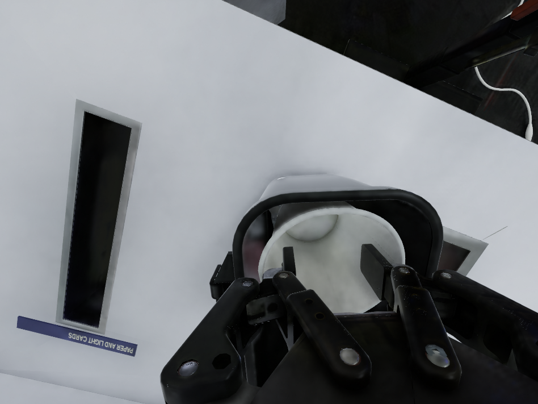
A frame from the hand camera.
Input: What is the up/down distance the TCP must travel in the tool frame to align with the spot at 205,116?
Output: up 10.7cm
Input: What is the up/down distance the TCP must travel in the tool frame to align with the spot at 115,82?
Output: up 14.0cm
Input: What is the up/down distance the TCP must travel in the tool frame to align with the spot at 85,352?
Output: down 23.8cm
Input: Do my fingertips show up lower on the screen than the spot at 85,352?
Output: no
